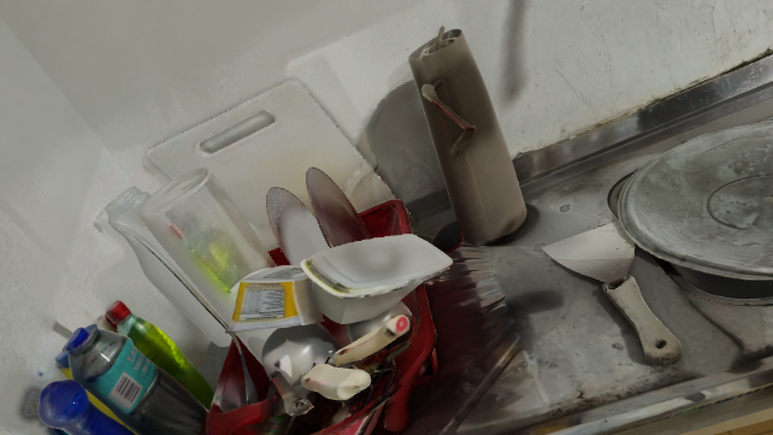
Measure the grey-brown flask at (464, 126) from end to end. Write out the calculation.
Physical span ≈ 29.4 cm
Opposite edges: (438, 36), (498, 239)
Span in pixels = √((498 - 438)² + (239 - 36)²) = 212 px
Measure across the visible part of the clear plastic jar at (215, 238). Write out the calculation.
Physical span ≈ 9.7 cm
Opposite edges: (180, 267), (244, 217)
Span in pixels = √((244 - 180)² + (267 - 217)²) = 81 px
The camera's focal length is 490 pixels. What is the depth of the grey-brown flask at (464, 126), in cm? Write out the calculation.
Depth = focal length × physical span / span in pixels = 490 × 29.4 / 212 = 68.0 cm
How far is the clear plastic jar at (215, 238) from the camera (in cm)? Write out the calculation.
Depth = focal length × physical span / span in pixels = 490 × 9.7 / 81 = 58.7 cm
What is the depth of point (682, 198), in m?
0.66
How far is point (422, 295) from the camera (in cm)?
59.5
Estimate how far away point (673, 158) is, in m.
0.71
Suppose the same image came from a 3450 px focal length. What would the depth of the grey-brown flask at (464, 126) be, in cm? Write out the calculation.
Depth = focal length × physical span / span in pixels = 3450 × 29.4 / 212 = 478.4 cm
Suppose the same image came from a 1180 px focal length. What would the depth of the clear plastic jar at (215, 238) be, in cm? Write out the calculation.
Depth = focal length × physical span / span in pixels = 1180 × 9.7 / 81 = 141.3 cm
